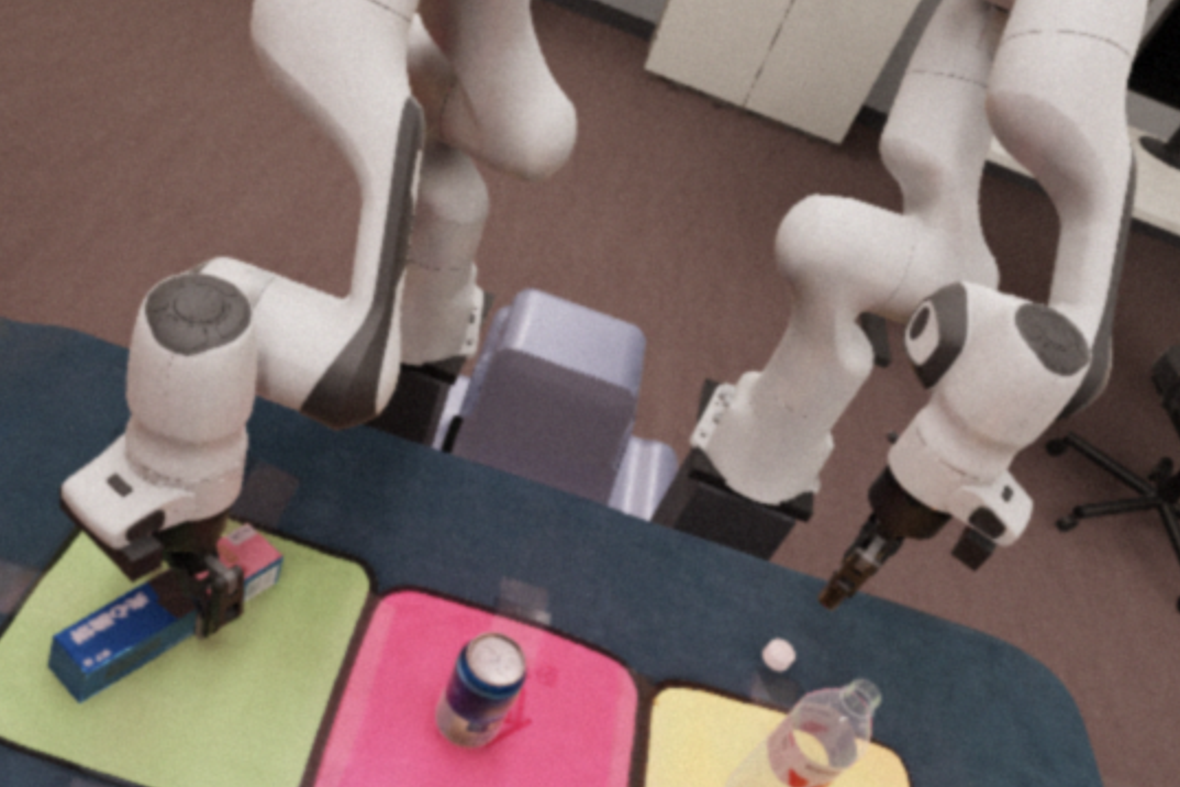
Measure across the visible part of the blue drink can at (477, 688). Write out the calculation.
Actual size ≈ 6.2 cm
Edge pixels: (449, 674), (511, 706)
Size in the image = √((511 - 449)² + (706 - 674)²) = 70 px
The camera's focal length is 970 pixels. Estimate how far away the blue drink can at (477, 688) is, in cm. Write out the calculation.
Depth = focal length · actual size / size in the image = 970 · 6.2 / 70 = 85.9 cm
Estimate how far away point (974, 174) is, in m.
1.029
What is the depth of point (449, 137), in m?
1.055
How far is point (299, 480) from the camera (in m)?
1.074
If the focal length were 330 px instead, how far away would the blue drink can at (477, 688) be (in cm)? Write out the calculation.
Depth = focal length · actual size / size in the image = 330 · 6.2 / 70 = 29.2 cm
